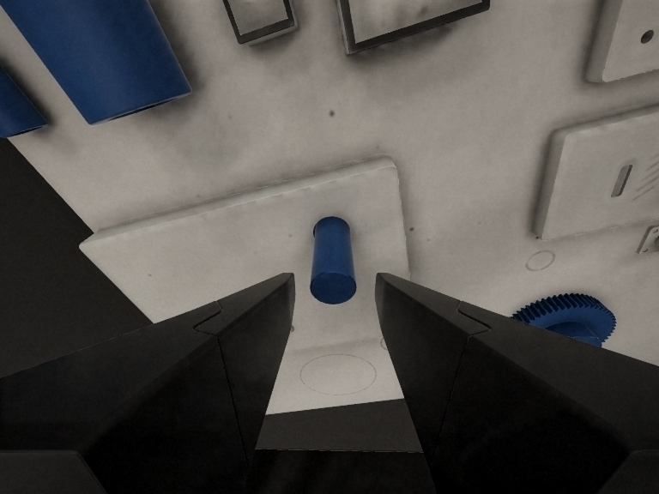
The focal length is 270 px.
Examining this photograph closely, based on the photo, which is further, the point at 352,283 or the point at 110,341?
the point at 352,283

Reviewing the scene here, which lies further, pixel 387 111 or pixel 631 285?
pixel 631 285

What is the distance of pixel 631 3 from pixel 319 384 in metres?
0.258

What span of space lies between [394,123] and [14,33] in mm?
137

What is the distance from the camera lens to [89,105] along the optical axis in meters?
0.074

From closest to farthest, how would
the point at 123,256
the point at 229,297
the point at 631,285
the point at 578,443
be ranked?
the point at 578,443, the point at 229,297, the point at 123,256, the point at 631,285

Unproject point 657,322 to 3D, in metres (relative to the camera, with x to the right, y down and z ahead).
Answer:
(0.218, 0.051, 0.177)

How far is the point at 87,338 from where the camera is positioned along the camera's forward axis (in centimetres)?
19.9

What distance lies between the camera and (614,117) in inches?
4.01

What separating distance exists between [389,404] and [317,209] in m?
0.230

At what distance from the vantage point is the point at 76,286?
16.8 cm

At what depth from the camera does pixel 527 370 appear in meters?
0.031

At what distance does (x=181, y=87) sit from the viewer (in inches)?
3.30

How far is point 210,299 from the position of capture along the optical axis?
5.75 inches

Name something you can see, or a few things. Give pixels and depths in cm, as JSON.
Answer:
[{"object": "blue peg", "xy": [335, 231], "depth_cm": 10.7}]

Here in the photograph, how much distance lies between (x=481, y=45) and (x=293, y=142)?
0.246 ft

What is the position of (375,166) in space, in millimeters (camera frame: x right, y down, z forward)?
(18, -32, 106)

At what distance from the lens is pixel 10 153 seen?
0.120 meters
